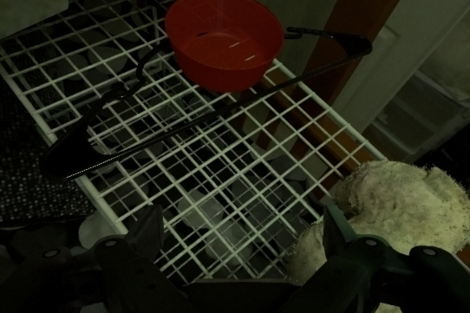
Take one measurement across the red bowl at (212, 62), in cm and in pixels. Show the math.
Real span ≈ 12.1 cm
Opposite edges: (171, 5), (267, 69)
Apparent span = √((267 - 171)² + (69 - 5)²) = 115 px
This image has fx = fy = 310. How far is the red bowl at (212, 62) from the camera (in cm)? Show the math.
Distance from the camera = focal length × real span / apparent span = 310 × 12.1 / 115 = 32.6 cm
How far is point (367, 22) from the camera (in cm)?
47.0
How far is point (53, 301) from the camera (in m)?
0.110
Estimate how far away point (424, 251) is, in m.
0.110
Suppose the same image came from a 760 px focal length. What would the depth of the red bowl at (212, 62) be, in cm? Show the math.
Distance from the camera = focal length × real span / apparent span = 760 × 12.1 / 115 = 80.0 cm
